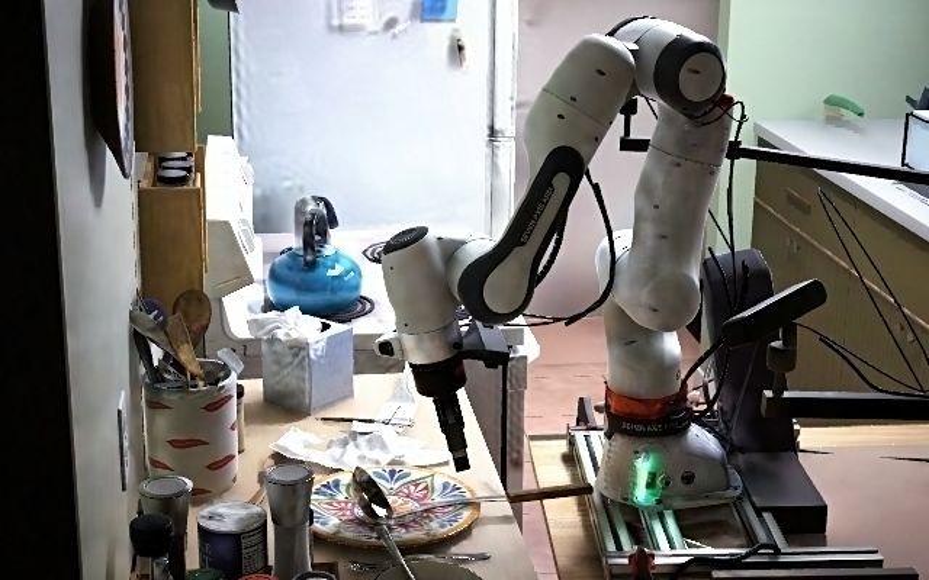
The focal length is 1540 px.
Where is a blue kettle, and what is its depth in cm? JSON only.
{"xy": [341, 282], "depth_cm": 308.8}
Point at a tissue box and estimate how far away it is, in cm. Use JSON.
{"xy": [295, 370], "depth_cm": 259.7}
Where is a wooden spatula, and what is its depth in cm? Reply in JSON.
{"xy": [189, 357], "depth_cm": 221.1}
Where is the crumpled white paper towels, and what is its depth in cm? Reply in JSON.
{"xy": [373, 447], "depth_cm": 244.8}
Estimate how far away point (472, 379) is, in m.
3.063
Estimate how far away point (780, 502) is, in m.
2.291
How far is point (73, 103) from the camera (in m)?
1.559
